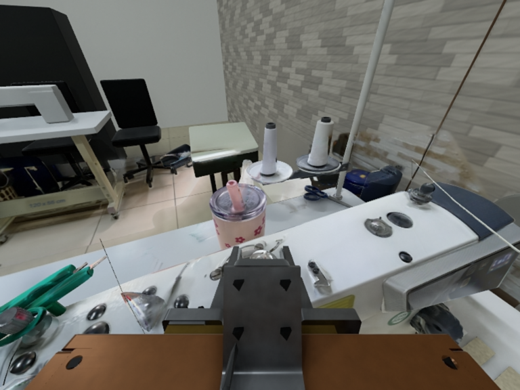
Operator: Left or right of the gripper: the tumbler straw located at column 231, row 188?
Robot: Pretty sure it's left.
Operator: How far left/right must the TCP travel to sit in line with the white thread cone located at column 268, row 155?
Robot: 1.9 cm to the right to line up with the white thread cone located at column 268, row 155.
Operator: Test item: indicate whether the spot at column 421, row 229 is located left or right of the gripper.
Robot: Pretty sure it's right.
Operator: distance left right from fingers to the spot at column 327, row 166?
Robot: I'd say 18.4 cm to the right.
Operator: Is the separation between the spot at column 428, row 213 and the tool tip below 30 cm? Reply YES or NO.
Robot: YES.
